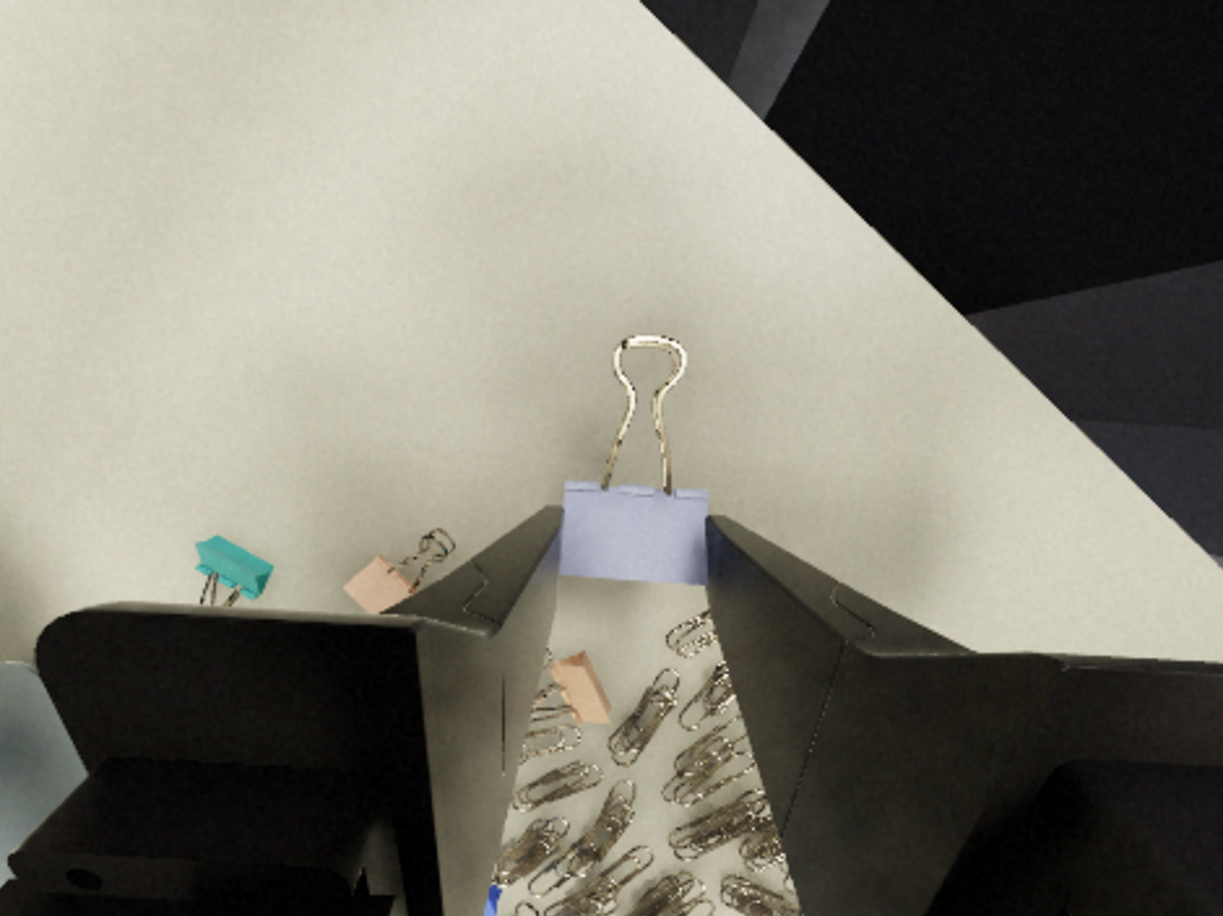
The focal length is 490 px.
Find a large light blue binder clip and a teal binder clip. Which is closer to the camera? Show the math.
Large light blue binder clip: pixel (615, 532), depth ≈ 10.7 cm
Teal binder clip: pixel (232, 571), depth ≈ 14.7 cm
Compare the depths: 10.7 < 14.7
Closer: large light blue binder clip
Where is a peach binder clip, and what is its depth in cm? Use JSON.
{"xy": [576, 680], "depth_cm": 14.7}
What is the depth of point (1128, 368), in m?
0.326
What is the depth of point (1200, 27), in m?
0.727
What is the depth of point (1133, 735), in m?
0.037
